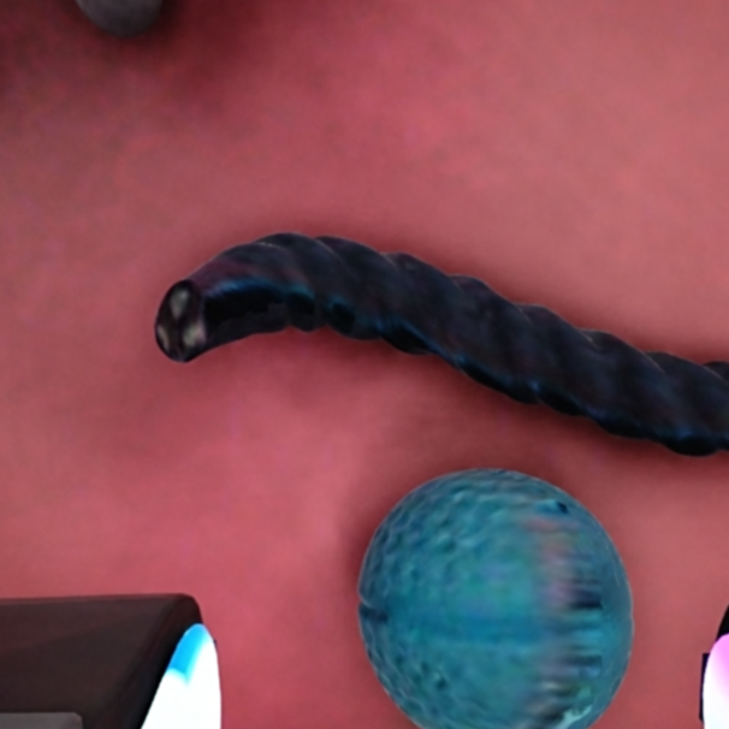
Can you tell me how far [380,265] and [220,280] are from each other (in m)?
0.025

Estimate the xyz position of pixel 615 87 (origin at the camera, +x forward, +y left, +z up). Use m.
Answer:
(0.123, -0.043, 0.048)

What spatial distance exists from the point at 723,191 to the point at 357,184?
0.064 m

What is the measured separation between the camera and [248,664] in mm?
134

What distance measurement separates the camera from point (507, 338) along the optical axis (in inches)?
4.40

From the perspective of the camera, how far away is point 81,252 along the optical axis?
0.415 ft

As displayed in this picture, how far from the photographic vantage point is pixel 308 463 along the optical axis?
13.0cm

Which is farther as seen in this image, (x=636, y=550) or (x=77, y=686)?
(x=636, y=550)

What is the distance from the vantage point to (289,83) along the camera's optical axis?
0.123 metres

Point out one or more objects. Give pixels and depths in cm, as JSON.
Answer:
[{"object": "dark blue twisted cord", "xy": [496, 342], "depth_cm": 11.2}, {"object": "blue ball", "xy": [455, 599], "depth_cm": 9.4}]

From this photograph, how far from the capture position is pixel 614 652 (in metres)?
0.096

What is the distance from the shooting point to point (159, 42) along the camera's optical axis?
12.3 centimetres

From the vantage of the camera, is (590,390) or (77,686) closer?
(77,686)

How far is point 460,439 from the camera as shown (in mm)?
129

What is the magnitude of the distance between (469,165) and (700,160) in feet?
0.131

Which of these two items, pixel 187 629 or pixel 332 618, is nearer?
pixel 187 629

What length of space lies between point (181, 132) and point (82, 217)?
0.023 m

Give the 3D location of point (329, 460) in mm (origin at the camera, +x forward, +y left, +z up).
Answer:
(130, 6, -17)
